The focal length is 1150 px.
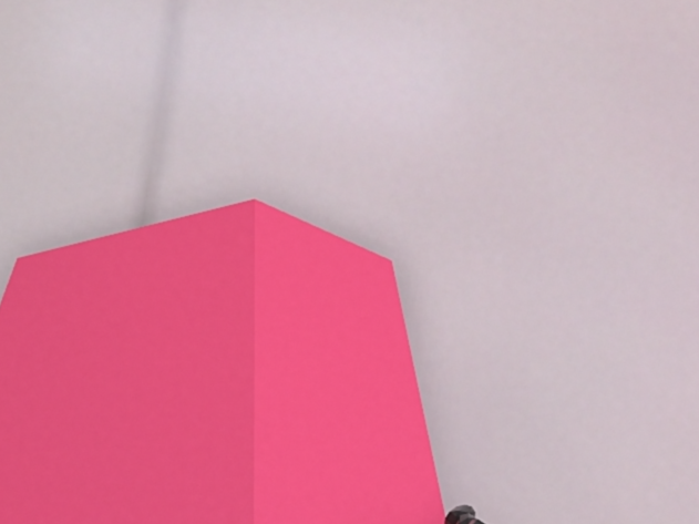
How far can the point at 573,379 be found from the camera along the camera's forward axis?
6.58 inches

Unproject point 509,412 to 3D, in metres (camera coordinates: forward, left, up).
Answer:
(0.165, -0.023, -0.022)

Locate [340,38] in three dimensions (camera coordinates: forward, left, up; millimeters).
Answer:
(181, 1, 35)

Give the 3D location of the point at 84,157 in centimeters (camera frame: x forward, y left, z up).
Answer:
(17.4, 4.0, 1.6)

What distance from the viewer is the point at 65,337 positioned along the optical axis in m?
0.13

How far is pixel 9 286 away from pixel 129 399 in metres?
0.04

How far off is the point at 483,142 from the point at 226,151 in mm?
39

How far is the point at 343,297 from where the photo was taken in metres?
0.14

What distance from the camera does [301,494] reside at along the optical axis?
100 millimetres

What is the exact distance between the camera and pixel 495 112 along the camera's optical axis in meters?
0.18

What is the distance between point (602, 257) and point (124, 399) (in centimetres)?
8.5

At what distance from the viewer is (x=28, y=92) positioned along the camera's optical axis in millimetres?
177

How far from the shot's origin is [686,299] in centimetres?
17.1

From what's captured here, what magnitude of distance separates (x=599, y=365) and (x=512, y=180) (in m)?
0.03

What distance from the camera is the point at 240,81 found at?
0.18 m

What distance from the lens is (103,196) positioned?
17.3 centimetres

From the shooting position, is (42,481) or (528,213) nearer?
(42,481)

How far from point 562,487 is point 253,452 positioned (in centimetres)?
7.3

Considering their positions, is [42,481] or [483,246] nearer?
[42,481]

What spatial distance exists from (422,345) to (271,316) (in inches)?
1.90
